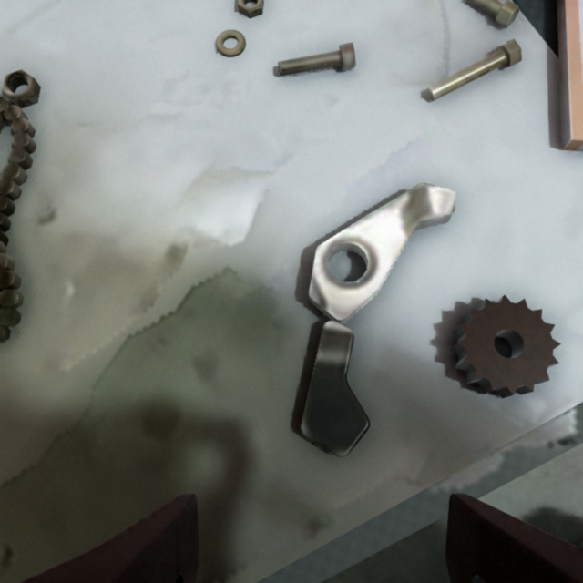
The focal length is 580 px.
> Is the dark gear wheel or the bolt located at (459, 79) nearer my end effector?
The dark gear wheel
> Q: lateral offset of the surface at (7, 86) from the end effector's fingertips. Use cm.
12cm left
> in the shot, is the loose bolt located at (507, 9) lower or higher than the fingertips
Higher
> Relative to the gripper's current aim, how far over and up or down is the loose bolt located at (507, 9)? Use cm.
8cm right, 12cm up
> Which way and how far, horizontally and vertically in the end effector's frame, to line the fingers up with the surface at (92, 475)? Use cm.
7cm left, 4cm down
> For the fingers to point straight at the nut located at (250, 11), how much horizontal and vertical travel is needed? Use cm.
2cm left, 12cm up
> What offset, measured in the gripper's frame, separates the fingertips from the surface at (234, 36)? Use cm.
3cm left, 11cm up, 15cm forward
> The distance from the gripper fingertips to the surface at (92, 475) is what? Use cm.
Roughly 11cm
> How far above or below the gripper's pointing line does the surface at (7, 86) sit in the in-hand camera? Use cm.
9cm up
